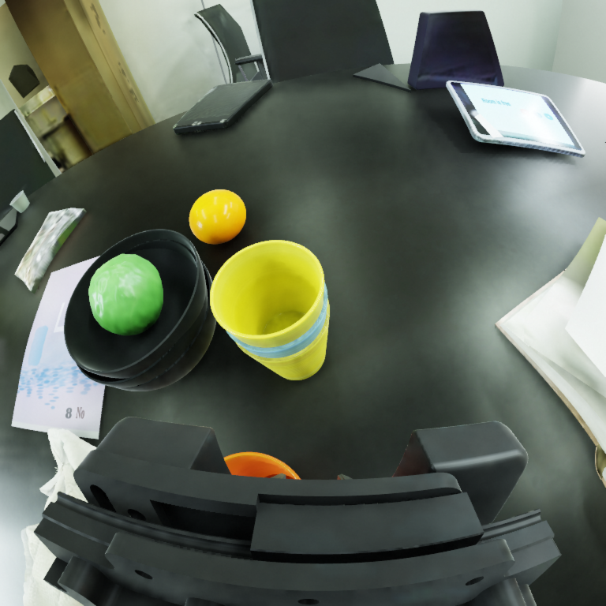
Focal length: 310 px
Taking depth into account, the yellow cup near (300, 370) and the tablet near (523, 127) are 57.3 cm apart.
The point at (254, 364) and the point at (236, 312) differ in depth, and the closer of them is the point at (236, 312).
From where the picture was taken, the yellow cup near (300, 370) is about 25.1 cm away.
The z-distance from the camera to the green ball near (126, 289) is 24.8 cm.
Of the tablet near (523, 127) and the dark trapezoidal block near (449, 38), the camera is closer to the tablet.
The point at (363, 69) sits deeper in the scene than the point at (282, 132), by 17.3 cm.
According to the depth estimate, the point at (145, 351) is 28.9 cm from the camera.
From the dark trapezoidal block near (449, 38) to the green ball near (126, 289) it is 81.5 cm.
